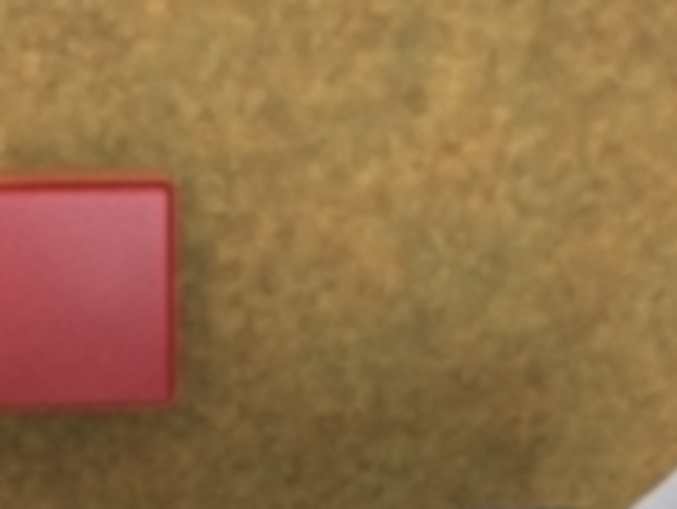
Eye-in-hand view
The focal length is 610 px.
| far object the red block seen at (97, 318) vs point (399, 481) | point (399, 481) |
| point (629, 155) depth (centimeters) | 15.3 |
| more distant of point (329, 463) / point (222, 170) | point (329, 463) |
